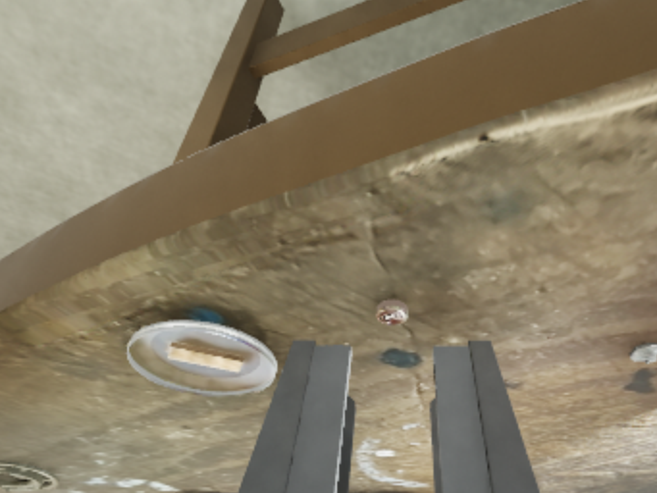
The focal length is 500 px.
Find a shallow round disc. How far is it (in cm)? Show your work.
Pixel: (234, 353)
Opposite edges: (129, 346), (277, 370)
Apparent span = √((277 - 129)² + (370 - 346)²) = 150 px
True span ≈ 3.6 cm
Depth = focal length × true span / apparent span = 500 × 3.6 / 150 = 12.0 cm
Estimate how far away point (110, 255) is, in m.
0.109
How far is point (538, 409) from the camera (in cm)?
15.8
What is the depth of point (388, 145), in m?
0.088
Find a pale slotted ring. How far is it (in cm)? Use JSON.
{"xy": [16, 486], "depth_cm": 20.8}
